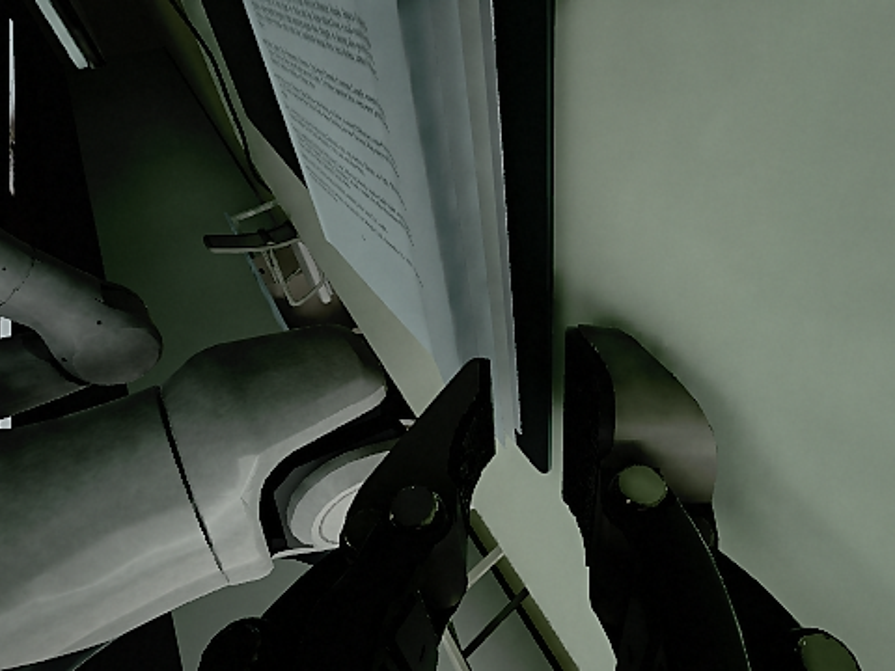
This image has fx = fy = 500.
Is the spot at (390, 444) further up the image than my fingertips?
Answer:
no
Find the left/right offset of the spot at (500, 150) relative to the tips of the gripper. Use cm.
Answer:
left 0.7
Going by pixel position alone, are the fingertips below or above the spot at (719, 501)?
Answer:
above
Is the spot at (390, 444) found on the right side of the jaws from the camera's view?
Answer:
no
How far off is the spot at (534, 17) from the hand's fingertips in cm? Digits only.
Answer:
7.7
